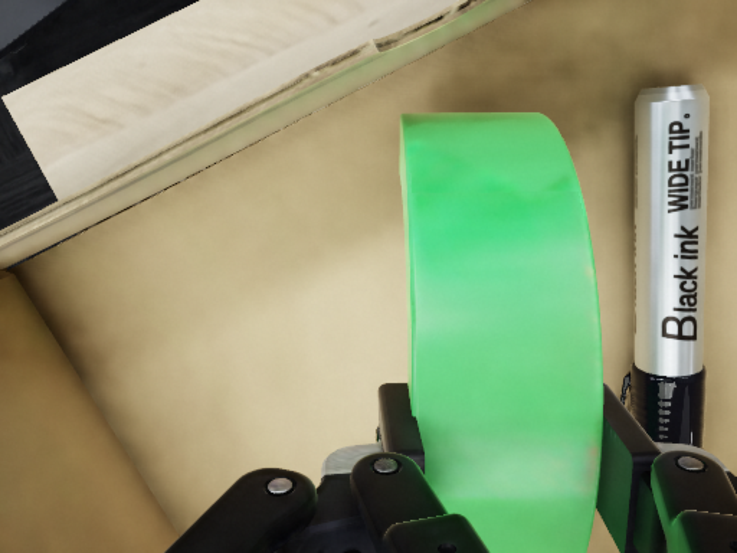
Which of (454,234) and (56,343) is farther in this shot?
(56,343)

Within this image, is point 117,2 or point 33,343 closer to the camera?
point 33,343

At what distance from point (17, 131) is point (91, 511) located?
3.368ft

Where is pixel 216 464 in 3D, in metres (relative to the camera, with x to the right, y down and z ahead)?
(-0.055, 0.068, 0.252)

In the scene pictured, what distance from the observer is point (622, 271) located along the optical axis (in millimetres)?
234

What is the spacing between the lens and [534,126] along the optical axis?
0.180m

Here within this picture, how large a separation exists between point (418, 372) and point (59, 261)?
0.482ft

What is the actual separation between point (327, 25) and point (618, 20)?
9.0 centimetres

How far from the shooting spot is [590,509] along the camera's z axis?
150 millimetres

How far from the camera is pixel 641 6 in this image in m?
0.213

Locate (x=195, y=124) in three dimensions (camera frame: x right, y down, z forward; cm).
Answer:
(-5.7, -5.0, 22.6)

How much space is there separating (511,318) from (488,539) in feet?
0.165

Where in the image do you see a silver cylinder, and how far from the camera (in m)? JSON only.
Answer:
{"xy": [671, 330], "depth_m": 0.217}

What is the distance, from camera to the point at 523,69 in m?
0.218

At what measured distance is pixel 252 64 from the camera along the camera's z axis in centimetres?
22.1

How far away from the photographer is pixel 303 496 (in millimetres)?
113

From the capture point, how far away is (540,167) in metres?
0.164

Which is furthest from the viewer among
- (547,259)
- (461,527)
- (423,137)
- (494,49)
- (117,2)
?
(117,2)
